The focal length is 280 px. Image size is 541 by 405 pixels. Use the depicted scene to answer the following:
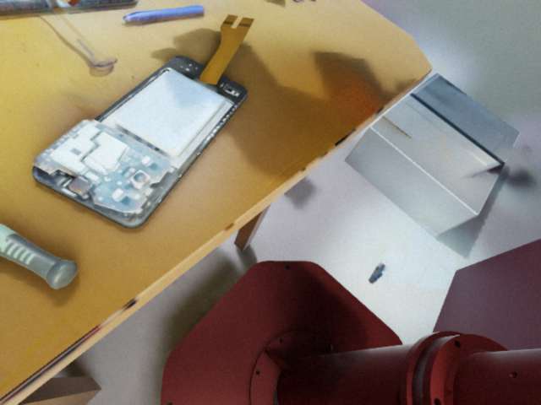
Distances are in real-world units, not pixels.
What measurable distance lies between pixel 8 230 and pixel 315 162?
208mm

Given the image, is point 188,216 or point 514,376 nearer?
point 188,216

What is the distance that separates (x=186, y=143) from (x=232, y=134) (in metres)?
0.044

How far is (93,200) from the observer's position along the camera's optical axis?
0.167 metres

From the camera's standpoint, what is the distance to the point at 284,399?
0.584m

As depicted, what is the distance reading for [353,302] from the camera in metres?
0.799

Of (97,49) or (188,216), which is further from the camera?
(97,49)

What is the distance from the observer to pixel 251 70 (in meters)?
0.285

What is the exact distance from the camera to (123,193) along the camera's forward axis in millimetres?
174

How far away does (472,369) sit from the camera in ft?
0.797

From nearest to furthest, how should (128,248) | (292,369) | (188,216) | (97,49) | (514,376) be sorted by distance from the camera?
(128,248)
(188,216)
(514,376)
(97,49)
(292,369)

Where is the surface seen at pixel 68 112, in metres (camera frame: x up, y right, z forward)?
(0.065, -0.146, 0.204)

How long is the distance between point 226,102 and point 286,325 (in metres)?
0.624

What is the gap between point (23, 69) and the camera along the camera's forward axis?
0.213 metres

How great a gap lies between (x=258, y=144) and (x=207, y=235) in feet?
0.304

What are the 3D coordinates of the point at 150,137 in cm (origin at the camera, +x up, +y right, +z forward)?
(4.5, -8.5, 19.9)

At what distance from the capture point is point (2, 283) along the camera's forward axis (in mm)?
143
